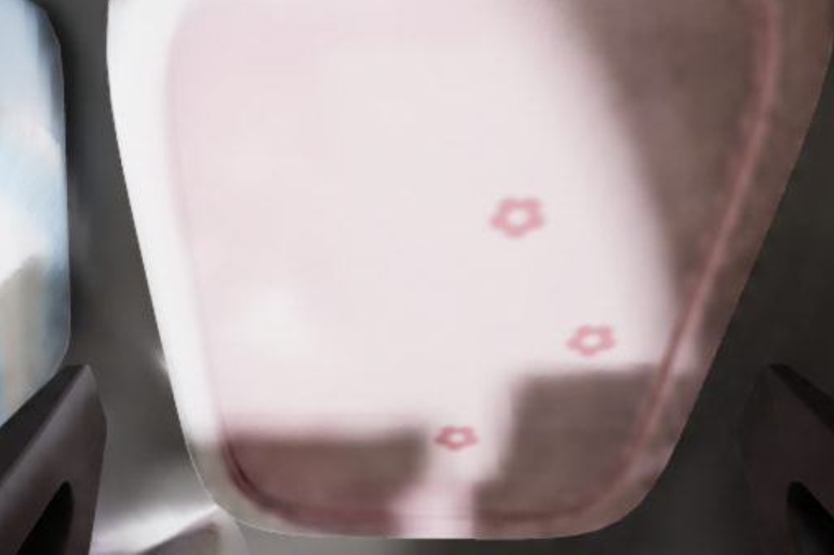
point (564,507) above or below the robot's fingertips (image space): below
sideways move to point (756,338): right 7.0 centimetres
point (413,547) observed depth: 23.9 centimetres
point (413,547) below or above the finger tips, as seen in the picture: below
